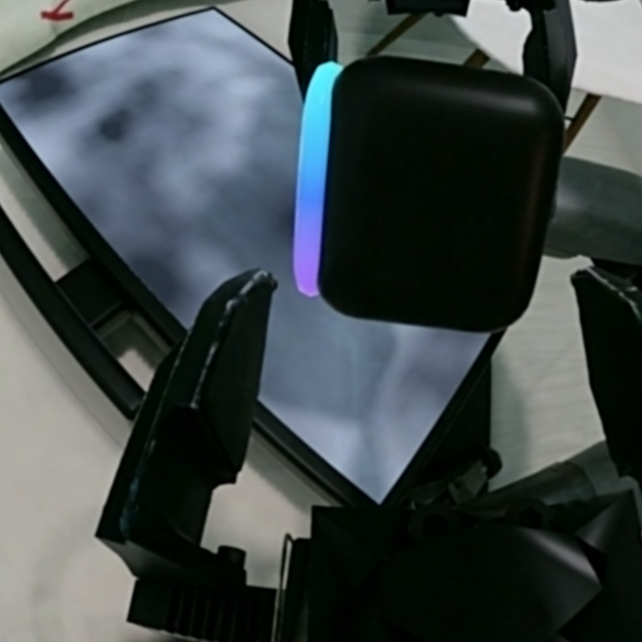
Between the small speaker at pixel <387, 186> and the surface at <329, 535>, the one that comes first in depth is the surface at <329, 535>.
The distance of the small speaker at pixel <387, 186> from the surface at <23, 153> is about 26 cm.
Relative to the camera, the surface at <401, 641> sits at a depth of 4 cm.
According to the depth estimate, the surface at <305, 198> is 12 cm from the camera.
